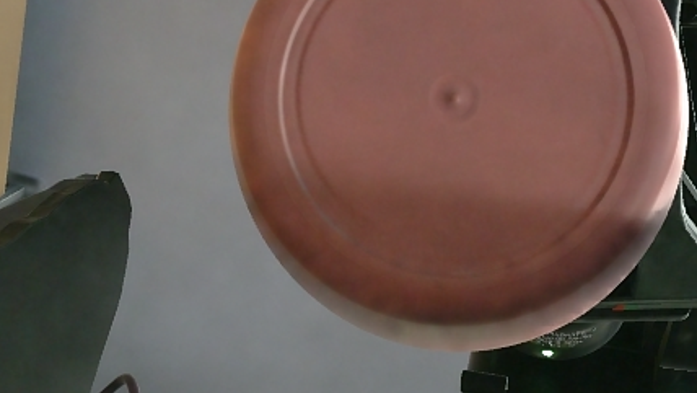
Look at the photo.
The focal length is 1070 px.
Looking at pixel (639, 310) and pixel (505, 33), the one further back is pixel (639, 310).
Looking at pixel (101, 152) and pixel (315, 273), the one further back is pixel (101, 152).
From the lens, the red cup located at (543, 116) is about 4.8 inches away.
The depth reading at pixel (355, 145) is 4.9 inches.
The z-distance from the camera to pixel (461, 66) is 4.9 inches.
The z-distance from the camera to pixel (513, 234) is 4.9 inches.
